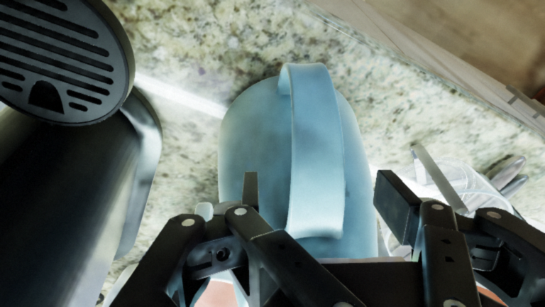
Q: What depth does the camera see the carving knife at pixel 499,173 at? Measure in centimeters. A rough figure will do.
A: From the lens, the carving knife at pixel 499,173 is about 33 centimeters away.
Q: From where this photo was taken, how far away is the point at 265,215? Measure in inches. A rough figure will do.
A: The camera is separated from the point at 265,215 by 7 inches.
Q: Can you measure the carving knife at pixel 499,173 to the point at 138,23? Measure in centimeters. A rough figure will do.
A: Taking depth into account, the carving knife at pixel 499,173 and the point at 138,23 are 38 centimeters apart.
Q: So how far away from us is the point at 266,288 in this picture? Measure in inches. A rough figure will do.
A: From the lens, the point at 266,288 is about 4 inches away.
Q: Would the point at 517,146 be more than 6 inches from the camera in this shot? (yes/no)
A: Yes
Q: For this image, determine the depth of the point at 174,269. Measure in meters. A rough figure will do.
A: The point at 174,269 lies at roughly 0.09 meters from the camera.
